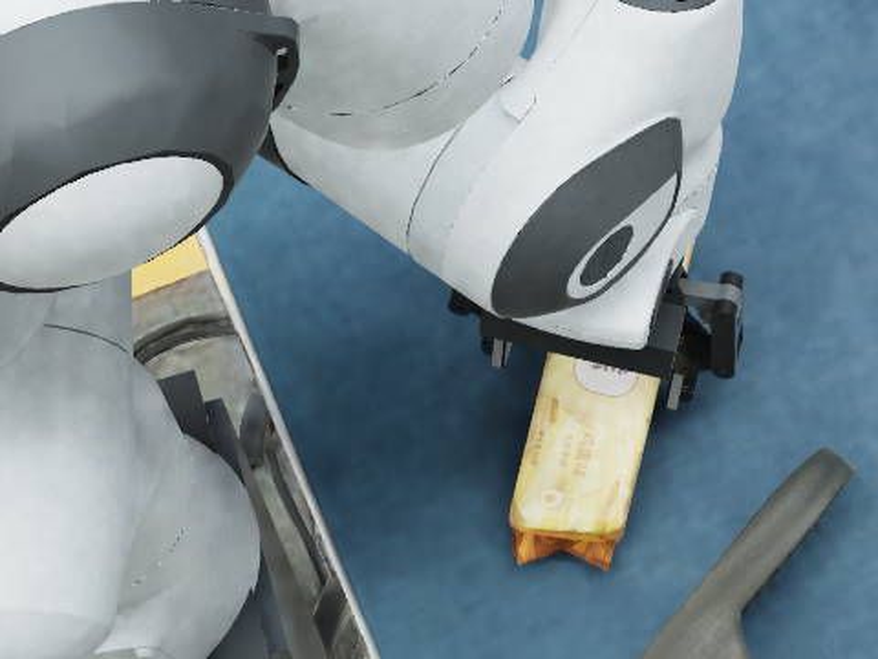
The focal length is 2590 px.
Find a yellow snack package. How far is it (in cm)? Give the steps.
Pixel: (611, 403)
Opposite edges: (523, 455), (634, 482)
Size in the image = sqrt((634 - 523)^2 + (482 - 455)^2) = 114 px
Actual size ≈ 5.9 cm
Depth = focal length * actual size / size in the image = 2590 * 5.9 / 114 = 134.0 cm
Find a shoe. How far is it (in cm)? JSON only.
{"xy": [811, 495], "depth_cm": 127.2}
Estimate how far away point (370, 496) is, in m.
1.353
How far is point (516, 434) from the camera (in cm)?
136.5
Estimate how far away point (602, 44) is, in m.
1.050
